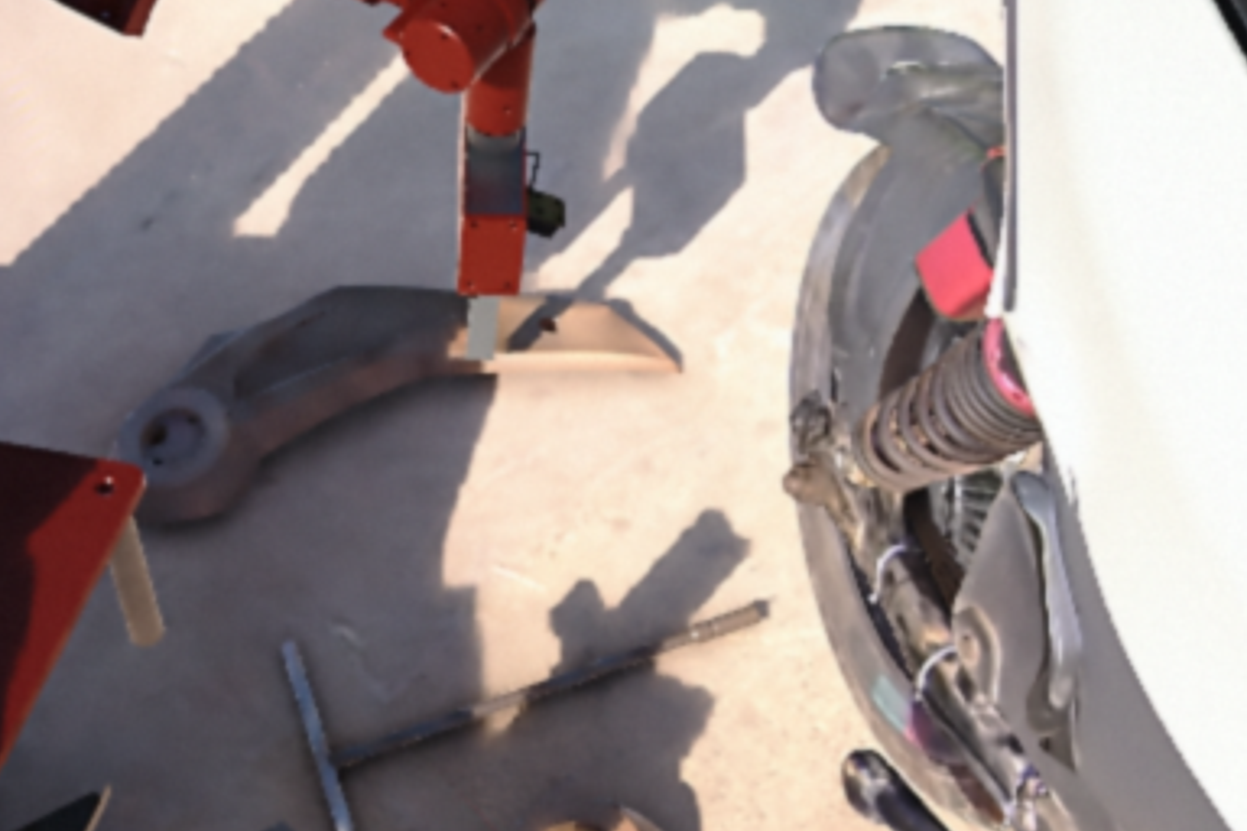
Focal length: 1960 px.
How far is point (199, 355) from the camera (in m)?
1.496
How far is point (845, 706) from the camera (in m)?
1.262
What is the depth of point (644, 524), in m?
1.378
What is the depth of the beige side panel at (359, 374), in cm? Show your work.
Physical span: about 38.1 cm
Edge pixels: (114, 449), (598, 302)
Span in pixels = sqrt((598 - 114)^2 + (449 - 302)^2) = 506 px
Depth = focal length * physical span / span in pixels = 1960 * 38.1 / 506 = 147.6 cm
